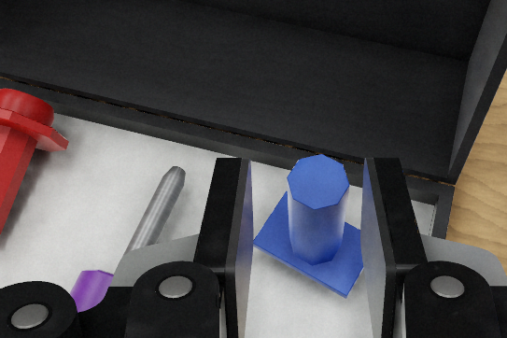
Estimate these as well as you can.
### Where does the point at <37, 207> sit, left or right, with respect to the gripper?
Left

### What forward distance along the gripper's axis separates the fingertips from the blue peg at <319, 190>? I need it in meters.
0.008m

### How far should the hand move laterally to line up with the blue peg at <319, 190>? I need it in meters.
0.003m to the right

